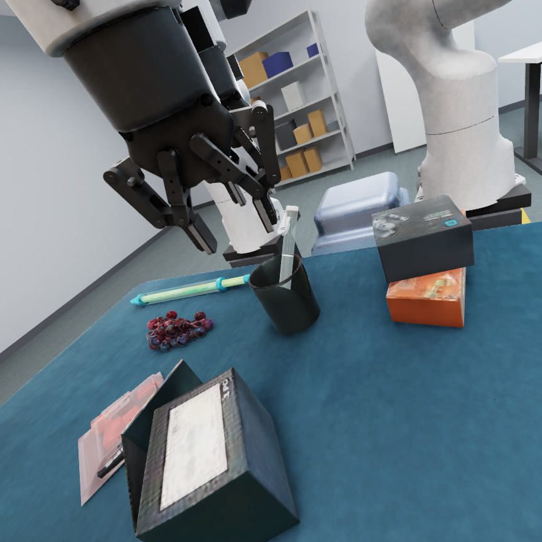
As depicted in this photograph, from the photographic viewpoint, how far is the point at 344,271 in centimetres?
51.0

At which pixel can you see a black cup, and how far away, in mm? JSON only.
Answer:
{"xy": [290, 305], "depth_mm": 403}

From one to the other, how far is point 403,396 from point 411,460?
2.31 inches

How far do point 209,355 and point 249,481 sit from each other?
0.935 ft

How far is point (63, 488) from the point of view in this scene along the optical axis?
390 mm

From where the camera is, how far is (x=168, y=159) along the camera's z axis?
0.673 ft

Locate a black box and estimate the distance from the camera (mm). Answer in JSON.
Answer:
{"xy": [183, 490], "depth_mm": 212}

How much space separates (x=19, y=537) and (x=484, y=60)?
863 mm

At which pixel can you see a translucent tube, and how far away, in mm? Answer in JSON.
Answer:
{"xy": [289, 230], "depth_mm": 417}

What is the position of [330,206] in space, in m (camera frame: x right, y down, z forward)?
(0.160, -0.175, 0.717)

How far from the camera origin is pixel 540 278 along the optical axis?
32.3cm

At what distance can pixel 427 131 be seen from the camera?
46.0 cm

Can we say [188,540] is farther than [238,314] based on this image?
No

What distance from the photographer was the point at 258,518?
22.9cm

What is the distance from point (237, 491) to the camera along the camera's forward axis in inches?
8.20

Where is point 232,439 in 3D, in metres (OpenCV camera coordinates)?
(-0.029, 0.130, 0.227)

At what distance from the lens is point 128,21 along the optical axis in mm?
144

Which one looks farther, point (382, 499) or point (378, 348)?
point (378, 348)

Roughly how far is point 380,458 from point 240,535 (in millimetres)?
132

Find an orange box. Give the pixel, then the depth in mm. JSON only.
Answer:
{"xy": [432, 296], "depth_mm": 318}

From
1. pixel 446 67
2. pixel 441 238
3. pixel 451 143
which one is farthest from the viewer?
pixel 451 143
